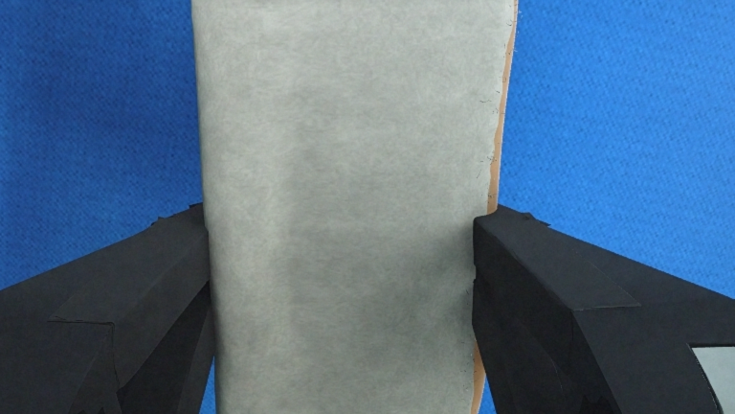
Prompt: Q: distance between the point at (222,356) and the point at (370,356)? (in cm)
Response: The point at (222,356) and the point at (370,356) sit about 3.1 centimeters from each other.

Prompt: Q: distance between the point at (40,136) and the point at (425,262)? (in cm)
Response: The point at (40,136) and the point at (425,262) sit about 13.5 centimeters from each other.

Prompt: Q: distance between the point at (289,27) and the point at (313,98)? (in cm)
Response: The point at (289,27) and the point at (313,98) sit about 1.3 centimeters from each other.

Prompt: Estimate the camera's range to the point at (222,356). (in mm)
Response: In camera coordinates, the point at (222,356) has a depth of 148 millimeters.

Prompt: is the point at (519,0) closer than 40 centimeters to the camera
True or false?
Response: true

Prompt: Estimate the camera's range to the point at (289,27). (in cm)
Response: The depth of the point at (289,27) is 12.6 centimeters.

